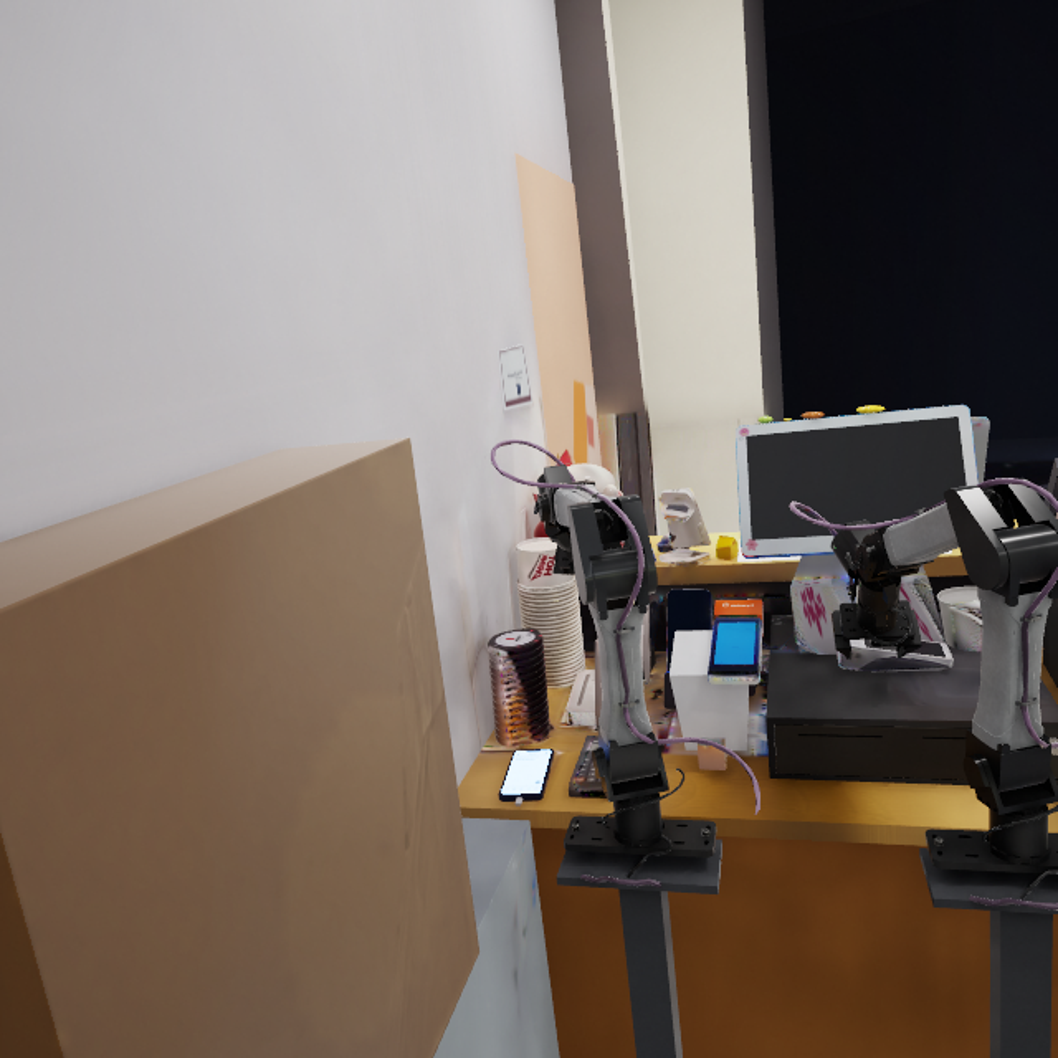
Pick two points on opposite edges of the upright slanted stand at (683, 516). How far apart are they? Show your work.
Physical size ≈ 15.7 cm
Edge pixels: (683, 489), (685, 566)
Apparent size = √((685 − 683)² + (566 − 489)²) = 77 px
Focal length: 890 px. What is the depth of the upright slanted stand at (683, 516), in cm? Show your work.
Depth = focal length × physical size ÷ apparent size = 890 × 15.7 ÷ 77 = 181.5 cm
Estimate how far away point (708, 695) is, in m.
1.467
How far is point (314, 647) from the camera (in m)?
0.731
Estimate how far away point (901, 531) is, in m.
1.178
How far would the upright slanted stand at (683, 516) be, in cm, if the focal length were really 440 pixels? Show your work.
Depth = focal length × physical size ÷ apparent size = 440 × 15.7 ÷ 77 = 89.7 cm
